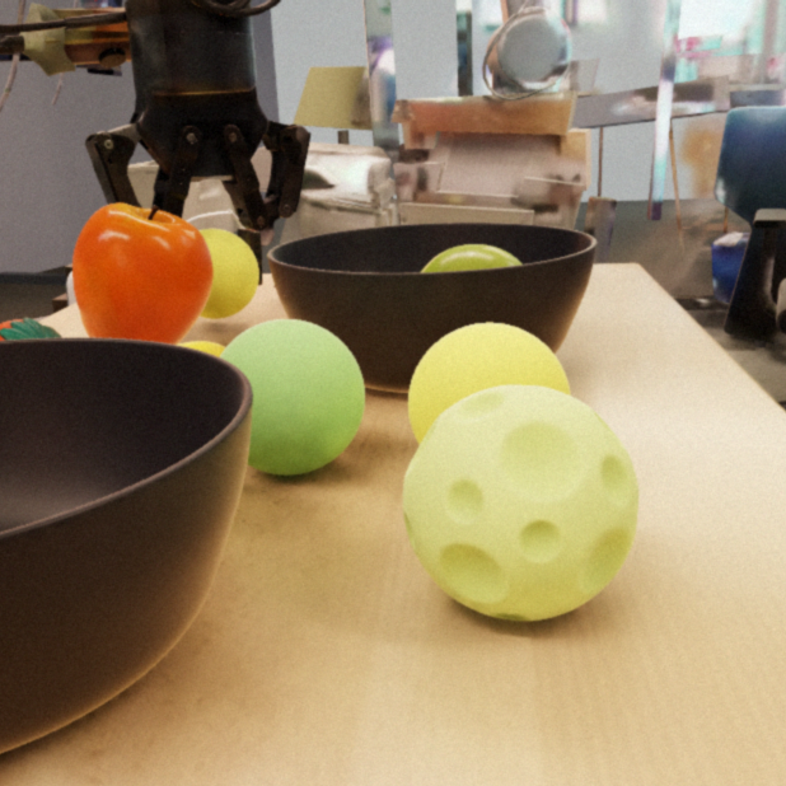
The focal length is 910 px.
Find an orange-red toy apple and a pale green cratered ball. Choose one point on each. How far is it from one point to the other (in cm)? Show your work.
Orange-red toy apple: at (131, 285), depth ≈ 47.9 cm
Pale green cratered ball: at (565, 506), depth ≈ 22.2 cm
Gap in the image plane ≈ 20.0 cm
Depth gap = 47.9 − 22.2 = 25.7 cm
Total distance = √(gap in the image plane² + depth gap²) = √(20.0² + 25.7²) = 32.6 cm
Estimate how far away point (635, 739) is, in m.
0.20
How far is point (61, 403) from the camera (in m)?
0.31
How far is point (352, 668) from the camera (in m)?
0.23
